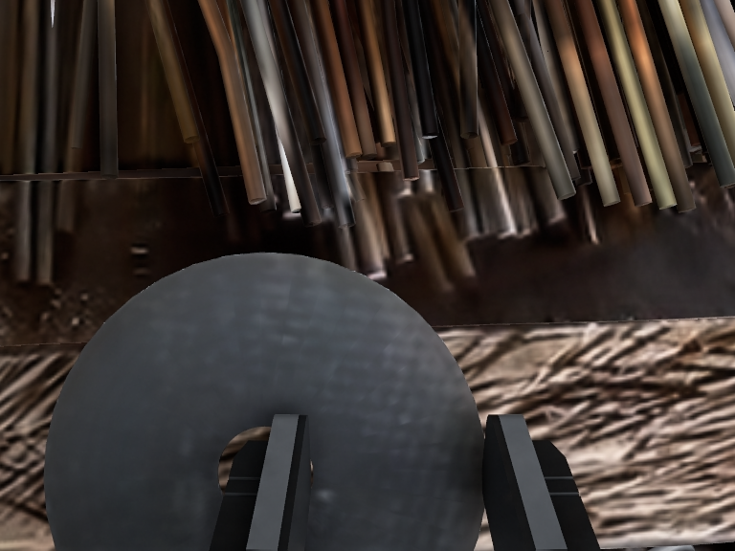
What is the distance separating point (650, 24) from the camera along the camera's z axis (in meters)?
0.262

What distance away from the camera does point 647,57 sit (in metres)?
0.242

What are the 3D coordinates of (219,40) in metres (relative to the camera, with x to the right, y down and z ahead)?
(-0.051, -0.080, 0.242)

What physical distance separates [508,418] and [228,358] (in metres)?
0.061

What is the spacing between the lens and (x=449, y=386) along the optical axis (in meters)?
0.154

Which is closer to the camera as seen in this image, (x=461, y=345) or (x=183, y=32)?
(x=461, y=345)

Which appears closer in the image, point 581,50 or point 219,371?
point 219,371

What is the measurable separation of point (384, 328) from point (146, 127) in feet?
0.550

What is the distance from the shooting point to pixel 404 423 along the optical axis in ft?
0.504

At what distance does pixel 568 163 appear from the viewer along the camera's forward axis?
247 mm

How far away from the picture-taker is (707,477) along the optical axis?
0.219 meters

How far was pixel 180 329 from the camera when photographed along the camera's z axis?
6.06 inches

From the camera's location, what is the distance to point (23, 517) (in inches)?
8.46

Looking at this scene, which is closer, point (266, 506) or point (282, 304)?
point (266, 506)

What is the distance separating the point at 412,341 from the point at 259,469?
43 millimetres

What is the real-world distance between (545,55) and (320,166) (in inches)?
3.79

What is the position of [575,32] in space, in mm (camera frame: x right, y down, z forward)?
(79, -93, 270)
